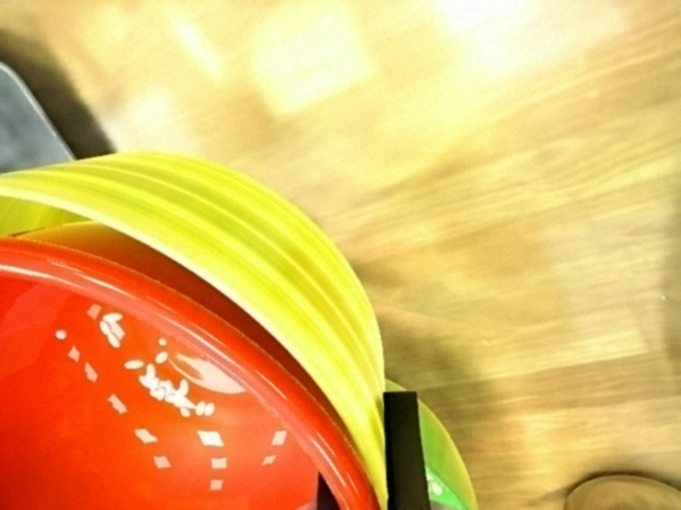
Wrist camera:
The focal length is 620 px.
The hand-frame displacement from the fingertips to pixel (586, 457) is 12.2 centimeters right, 15.7 centimeters down and 12.5 centimeters forward.
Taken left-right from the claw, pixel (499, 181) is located 6.2 centimeters right.
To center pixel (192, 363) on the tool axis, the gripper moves 4.4 centimeters left and 1.1 centimeters down.
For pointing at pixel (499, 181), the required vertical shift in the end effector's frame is down.
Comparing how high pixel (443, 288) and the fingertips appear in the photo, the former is higher.
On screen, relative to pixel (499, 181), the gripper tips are lower.
